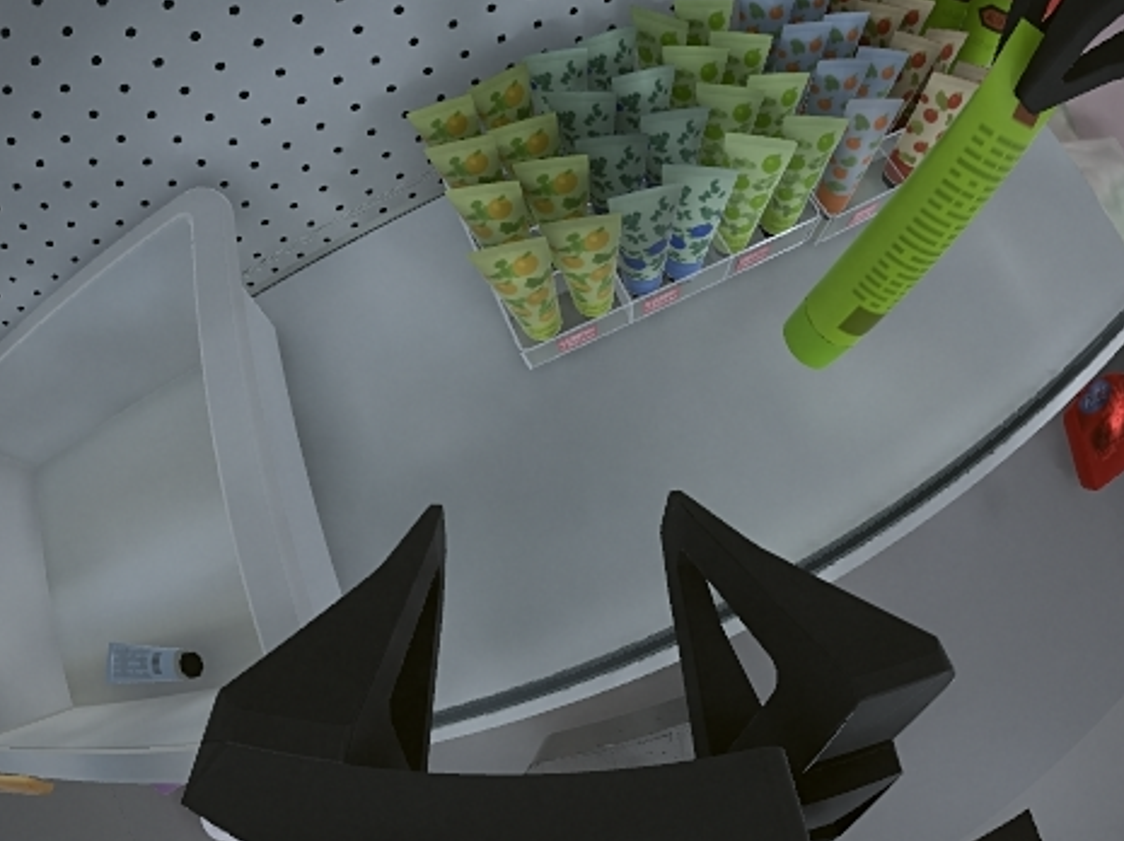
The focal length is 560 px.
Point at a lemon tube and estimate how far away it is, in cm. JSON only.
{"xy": [482, 209], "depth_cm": 26.5}
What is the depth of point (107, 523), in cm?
37.6
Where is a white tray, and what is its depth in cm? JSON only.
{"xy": [160, 467], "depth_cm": 37.9}
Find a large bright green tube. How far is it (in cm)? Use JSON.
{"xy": [992, 112], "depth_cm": 9.9}
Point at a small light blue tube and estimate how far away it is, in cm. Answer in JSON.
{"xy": [143, 660], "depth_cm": 30.8}
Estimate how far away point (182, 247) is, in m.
0.312
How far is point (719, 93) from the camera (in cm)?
24.8
